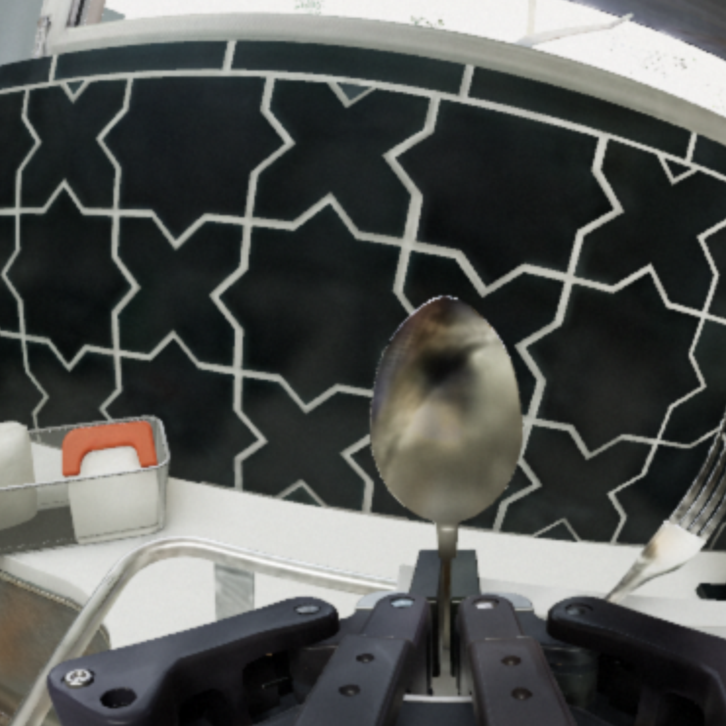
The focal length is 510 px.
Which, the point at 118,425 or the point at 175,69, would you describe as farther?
the point at 118,425

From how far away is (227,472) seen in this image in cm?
39.7

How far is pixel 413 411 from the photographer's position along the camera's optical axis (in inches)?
5.02

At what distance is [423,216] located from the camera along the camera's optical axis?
309 mm

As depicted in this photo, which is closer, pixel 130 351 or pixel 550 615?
pixel 550 615

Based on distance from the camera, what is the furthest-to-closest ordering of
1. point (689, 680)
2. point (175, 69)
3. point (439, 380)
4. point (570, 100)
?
point (175, 69)
point (570, 100)
point (439, 380)
point (689, 680)

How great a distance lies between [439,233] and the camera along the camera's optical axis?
0.311 meters

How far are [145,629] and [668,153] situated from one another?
0.442 meters

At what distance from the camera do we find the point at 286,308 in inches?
13.47

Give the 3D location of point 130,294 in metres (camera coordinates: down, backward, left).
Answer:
(-0.053, -0.354, 0.175)

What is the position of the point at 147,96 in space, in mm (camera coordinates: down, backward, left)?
(-183, -302, 155)

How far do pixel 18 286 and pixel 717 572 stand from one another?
65.4cm

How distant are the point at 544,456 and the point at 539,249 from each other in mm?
154

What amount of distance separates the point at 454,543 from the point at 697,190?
29.3 cm

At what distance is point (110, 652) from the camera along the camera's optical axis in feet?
0.235

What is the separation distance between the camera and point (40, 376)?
1.285 ft

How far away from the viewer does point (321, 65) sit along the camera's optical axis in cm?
28.3
